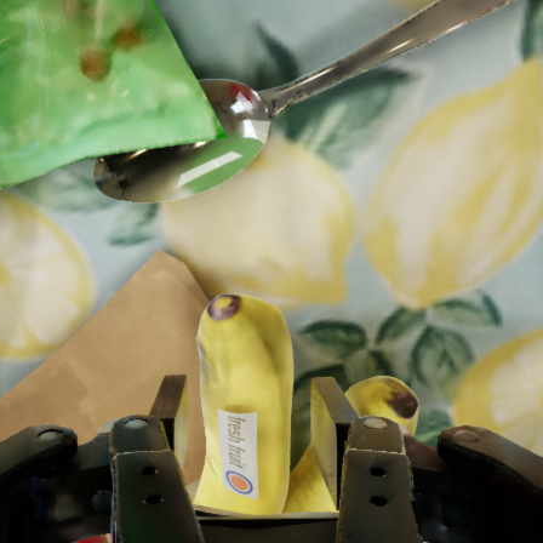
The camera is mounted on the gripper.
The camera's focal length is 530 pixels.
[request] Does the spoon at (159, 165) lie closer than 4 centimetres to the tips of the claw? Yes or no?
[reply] No
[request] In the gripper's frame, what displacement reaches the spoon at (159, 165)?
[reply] Left by 3.1 centimetres; up by 7.7 centimetres; forward by 2.6 centimetres
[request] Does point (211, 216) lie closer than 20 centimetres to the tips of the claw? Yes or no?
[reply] Yes
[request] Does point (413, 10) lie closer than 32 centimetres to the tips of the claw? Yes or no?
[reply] Yes
